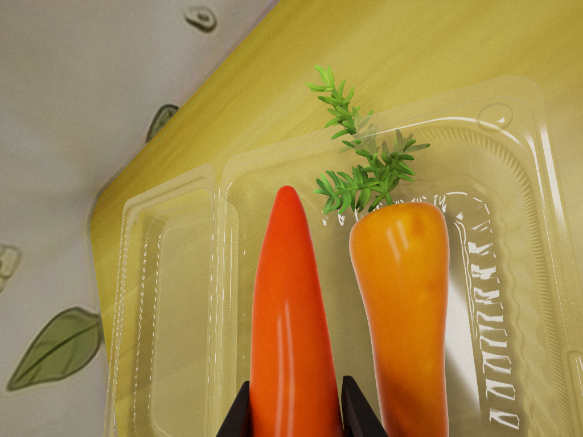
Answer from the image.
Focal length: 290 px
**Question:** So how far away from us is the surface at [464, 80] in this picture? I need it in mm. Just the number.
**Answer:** 154

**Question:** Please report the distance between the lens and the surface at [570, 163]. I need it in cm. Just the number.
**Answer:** 12.7

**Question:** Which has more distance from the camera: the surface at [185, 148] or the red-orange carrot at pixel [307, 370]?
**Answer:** surface at [185, 148]

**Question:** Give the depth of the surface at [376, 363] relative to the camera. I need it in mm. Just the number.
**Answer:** 129

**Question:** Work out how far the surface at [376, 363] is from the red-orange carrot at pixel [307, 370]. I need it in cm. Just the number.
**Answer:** 4.9

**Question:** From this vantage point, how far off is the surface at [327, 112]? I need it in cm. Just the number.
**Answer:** 19.6

